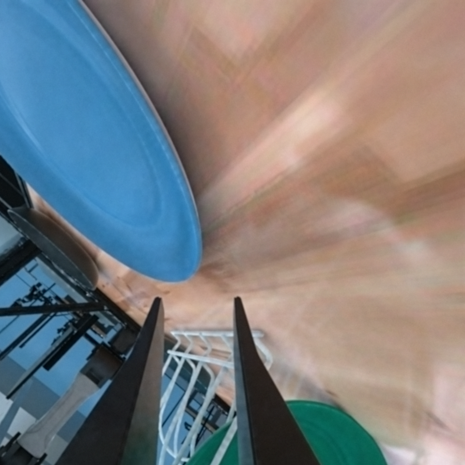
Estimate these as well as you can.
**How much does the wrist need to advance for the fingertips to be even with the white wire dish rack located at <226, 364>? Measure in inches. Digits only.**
2.7

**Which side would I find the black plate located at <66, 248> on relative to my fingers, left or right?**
left

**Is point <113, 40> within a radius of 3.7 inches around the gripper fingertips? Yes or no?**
no

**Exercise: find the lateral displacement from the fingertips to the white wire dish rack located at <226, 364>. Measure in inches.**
0.7 right

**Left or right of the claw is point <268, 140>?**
right

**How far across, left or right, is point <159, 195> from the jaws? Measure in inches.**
1.2 left

